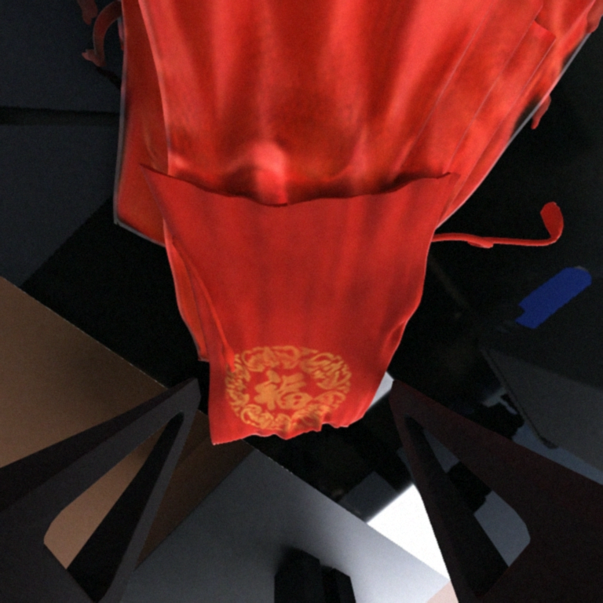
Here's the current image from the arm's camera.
Question: How much more depth does pixel <312, 444> have than pixel <186, 227>?
[a] 7.5 centimetres [b] 4.5 centimetres
Answer: a

Question: Is the red drawstring pouch seen at <333, 285> at a shallower depth than pixel <297, 157>?
[a] No [b] Yes
Answer: a

Question: Can you tell me which is farther away, pixel <210, 592> or pixel <84, 300>?
[a] pixel <210, 592> [b] pixel <84, 300>
Answer: a

Question: Distance of pixel <231, 330> from the lens?
[a] 4.5 centimetres [b] 8.4 centimetres
Answer: b

Question: I need the actual distance from pixel <210, 592> to the red drawstring pouch seen at <333, 285>, not the on-screen one.
[a] 68.4 centimetres [b] 33.1 centimetres [c] 16.0 centimetres
Answer: a

Question: depth of pixel <589, 147>
[a] 11.7 centimetres [b] 5.4 centimetres [c] 2.5 centimetres [d] 1.1 centimetres
Answer: a

Question: How far is pixel <312, 444> to pixel <186, 227>?
[a] 7.2 centimetres [b] 14.2 centimetres [c] 3.7 centimetres
Answer: b

Question: What's the straight distance from pixel <589, 147> over to pixel <297, 157>?
[a] 18.7 centimetres [b] 10.6 centimetres [c] 6.0 centimetres
Answer: a

